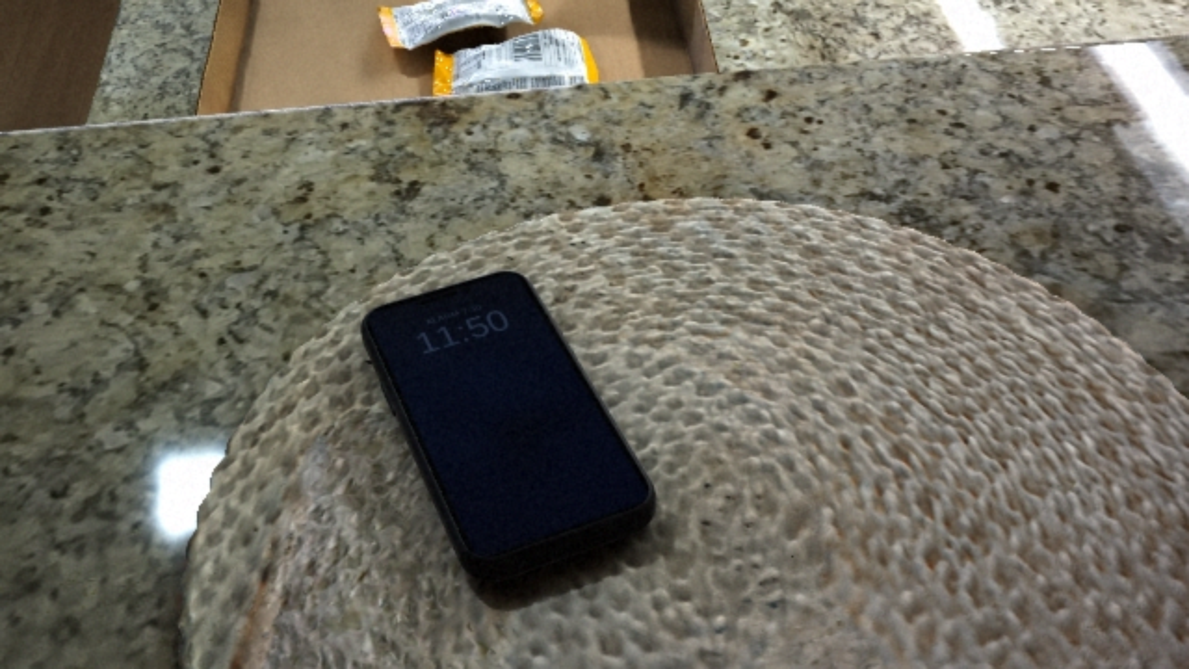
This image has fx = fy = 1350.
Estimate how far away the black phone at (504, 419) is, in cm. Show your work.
True size: about 7.4 cm
Edge pixels: (414, 461), (590, 381)
Apparent size = sqrt((590 - 414)^2 + (461 - 381)^2) = 193 px
Depth = focal length * true size / apparent size = 1350 * 7.4 / 193 = 51.8 cm
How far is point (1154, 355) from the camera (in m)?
0.55
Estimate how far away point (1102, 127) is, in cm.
66.4
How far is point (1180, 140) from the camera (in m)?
0.66
